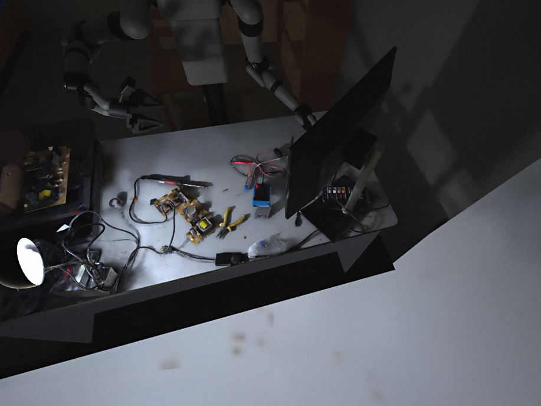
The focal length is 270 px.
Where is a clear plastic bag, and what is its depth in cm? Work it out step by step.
Location: (272, 242)
Opposite edges: (247, 250), (281, 241)
Size in pixels = √((281 − 247)² + (250 − 241)²) = 35 px
True size ≈ 12.2 cm
Depth = focal length × true size / size in pixels = 270 × 12.2 / 35 = 94.1 cm
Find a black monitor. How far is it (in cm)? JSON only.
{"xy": [340, 137], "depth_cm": 66.4}
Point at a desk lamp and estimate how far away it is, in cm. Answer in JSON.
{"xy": [23, 291], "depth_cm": 78.9}
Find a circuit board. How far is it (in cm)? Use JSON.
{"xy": [179, 197], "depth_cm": 102.6}
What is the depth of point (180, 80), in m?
1.84
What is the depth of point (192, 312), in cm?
148.8
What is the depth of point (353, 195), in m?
0.95
